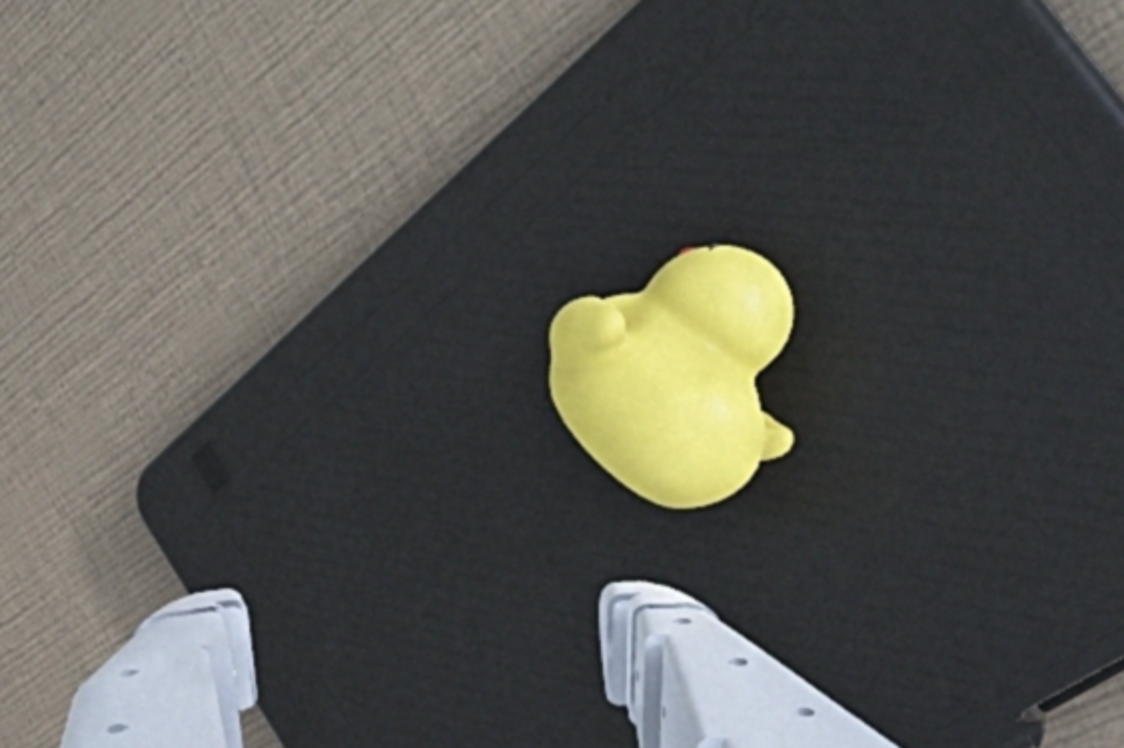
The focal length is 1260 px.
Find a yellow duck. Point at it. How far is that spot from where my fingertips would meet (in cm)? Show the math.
Where the fingertips would meet: pixel (476, 613), depth: about 13.5 cm
Yellow duck: pixel (693, 383), depth: about 14.1 cm
Forward = object depth - fingertip depth = 14.1 - 13.5 = 0.6 cm
Right of the fingertips: about 2.4 cm
Down from the fingertips: about -2.5 cm
Total distance = sqrt(forward^2 + right^2 + down^2) = sqrt(0.6^2 + 2.4^2 + (-2.5)^2) = 3.5 cm
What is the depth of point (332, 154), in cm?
21.2
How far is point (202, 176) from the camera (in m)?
0.223
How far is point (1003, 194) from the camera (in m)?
0.151
